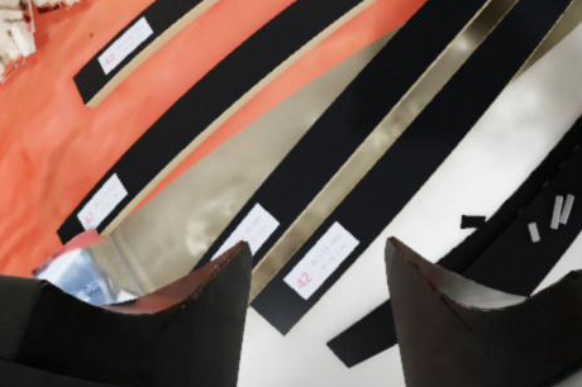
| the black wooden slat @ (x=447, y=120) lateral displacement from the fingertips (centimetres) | 10.0 right |
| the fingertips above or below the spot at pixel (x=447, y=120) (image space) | below |
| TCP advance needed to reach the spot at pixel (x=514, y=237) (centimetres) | 7.6 |
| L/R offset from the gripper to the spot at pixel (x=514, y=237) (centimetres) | 15.5 right |
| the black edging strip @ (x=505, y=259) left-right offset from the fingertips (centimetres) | 14.7 right |
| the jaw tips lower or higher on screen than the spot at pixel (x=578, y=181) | lower |
